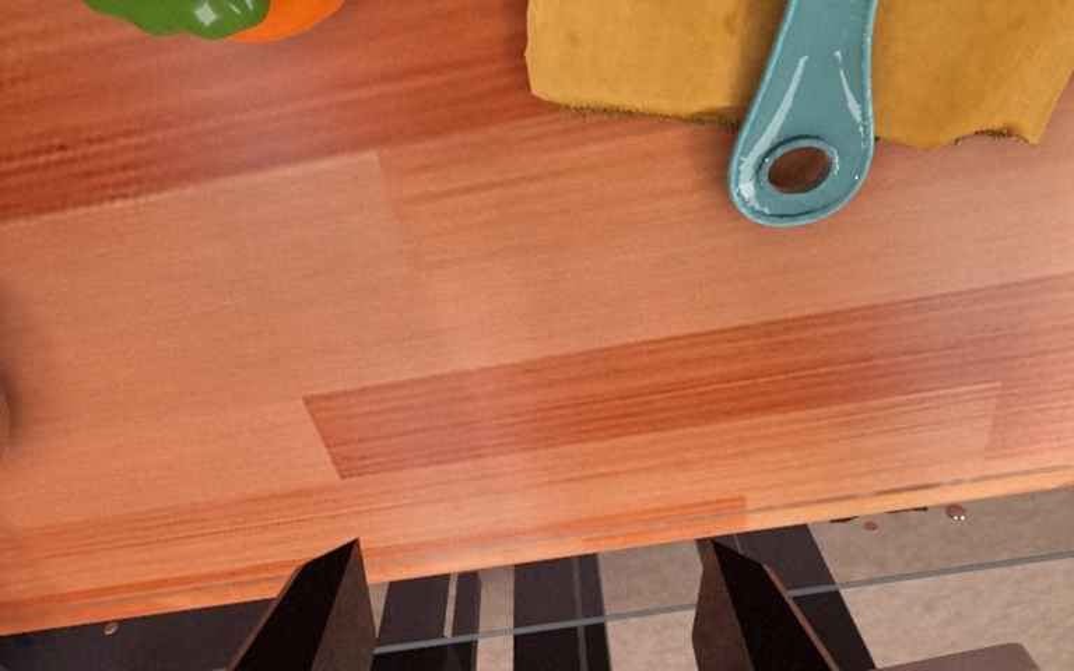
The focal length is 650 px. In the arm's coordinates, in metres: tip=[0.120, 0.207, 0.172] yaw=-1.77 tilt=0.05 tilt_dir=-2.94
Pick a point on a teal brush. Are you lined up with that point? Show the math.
Teal brush: at (820, 38)
Where the gripper would land: (529, 351)
Gap right in the picture: about 0.056 m
Gap up in the picture: about 0.079 m
Picture right, in the arm's axes = (cos(yaw), sin(yaw)) = (cos(-1.77), sin(-1.77)) = (-0.198, -0.980)
Picture up, in the arm's axes = (-sin(yaw), cos(yaw)) = (0.980, -0.198)
Move = gap right * picture right + gap up * picture up = 0.056 * (-0.198, -0.980) + 0.079 * (0.980, -0.198) = (0.066, -0.071) m
Target = tip + move = (0.120, 0.207) + (0.066, -0.071) = (0.186, 0.136) m
Length of the move = sqrt(0.066^2 + (-0.071)^2) = 0.097 m
Lined up (within 0.02 m)? 0.097 >= 0.02, so no
